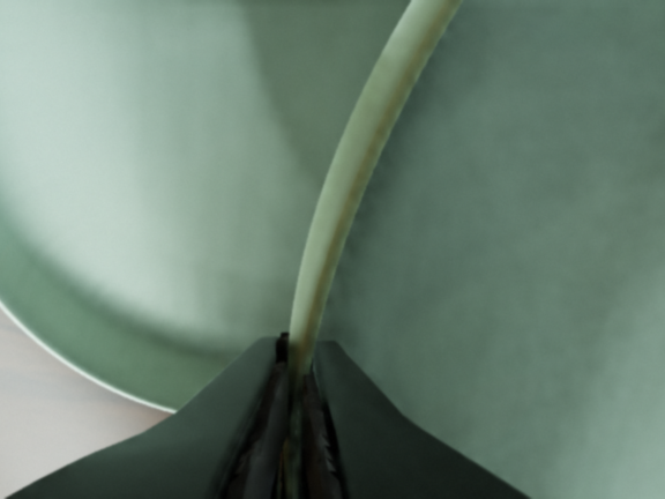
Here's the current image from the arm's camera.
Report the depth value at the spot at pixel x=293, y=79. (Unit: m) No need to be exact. 0.18 m
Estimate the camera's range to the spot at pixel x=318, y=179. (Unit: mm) 195 mm
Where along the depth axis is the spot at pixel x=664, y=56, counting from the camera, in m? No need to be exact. 0.11 m
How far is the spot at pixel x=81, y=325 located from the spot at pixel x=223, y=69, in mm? 68 mm
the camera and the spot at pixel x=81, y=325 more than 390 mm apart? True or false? False
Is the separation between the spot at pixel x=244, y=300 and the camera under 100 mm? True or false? False
